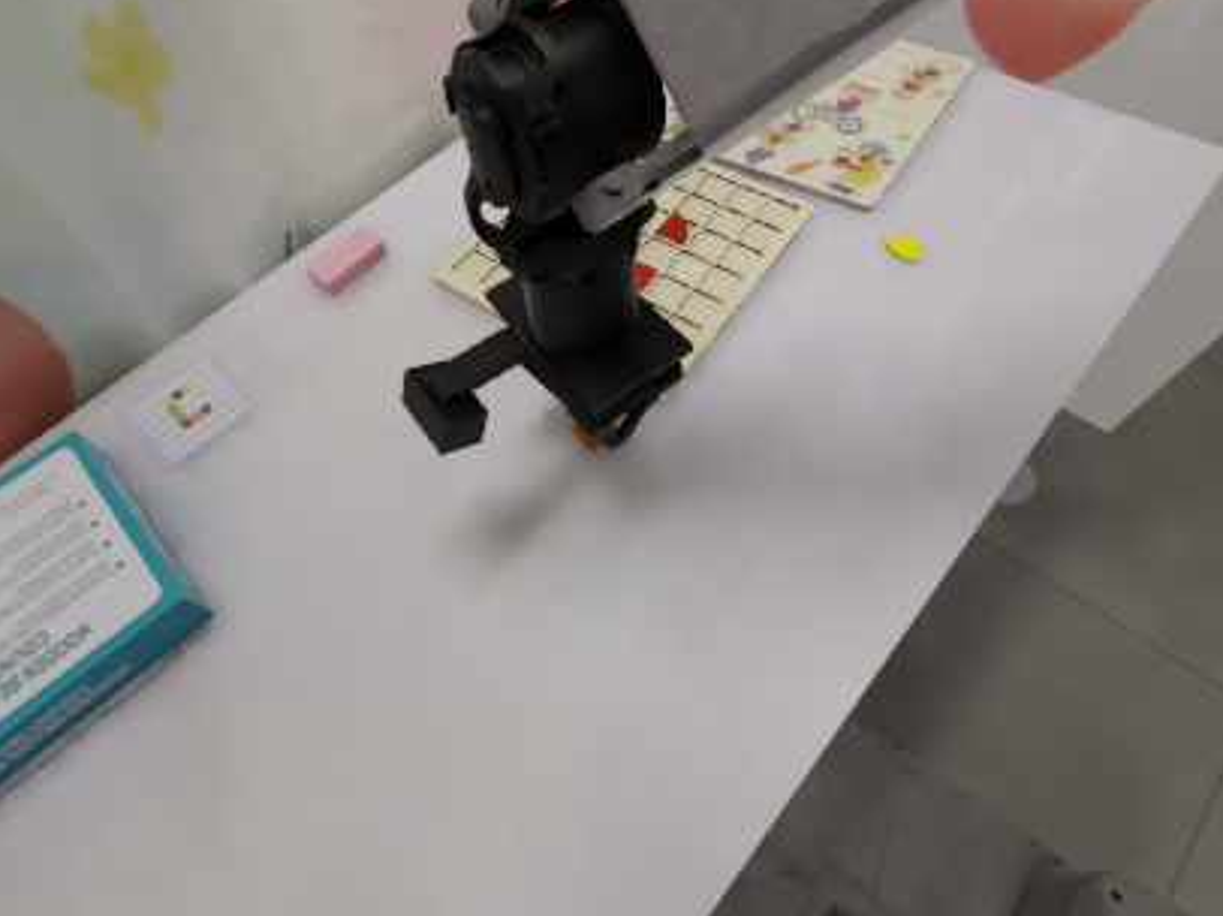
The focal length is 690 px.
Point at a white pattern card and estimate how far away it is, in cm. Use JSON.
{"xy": [164, 417], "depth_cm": 49.6}
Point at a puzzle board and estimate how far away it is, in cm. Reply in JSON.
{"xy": [914, 116], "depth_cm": 58.7}
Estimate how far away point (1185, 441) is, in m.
1.23
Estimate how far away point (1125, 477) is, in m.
1.21
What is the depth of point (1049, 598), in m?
1.12
